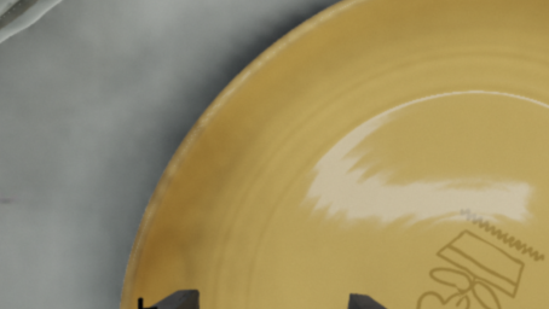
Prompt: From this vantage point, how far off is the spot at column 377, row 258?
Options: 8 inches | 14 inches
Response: 8 inches

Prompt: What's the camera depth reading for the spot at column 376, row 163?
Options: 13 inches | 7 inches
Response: 7 inches

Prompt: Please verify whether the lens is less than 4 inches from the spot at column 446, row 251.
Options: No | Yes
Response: No

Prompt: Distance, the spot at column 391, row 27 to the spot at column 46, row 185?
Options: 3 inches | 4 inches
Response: 4 inches

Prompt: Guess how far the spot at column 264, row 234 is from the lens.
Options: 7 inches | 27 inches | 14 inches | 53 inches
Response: 7 inches

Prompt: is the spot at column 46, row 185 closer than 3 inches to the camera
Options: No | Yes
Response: No

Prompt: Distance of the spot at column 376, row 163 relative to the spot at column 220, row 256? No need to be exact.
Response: 2 inches

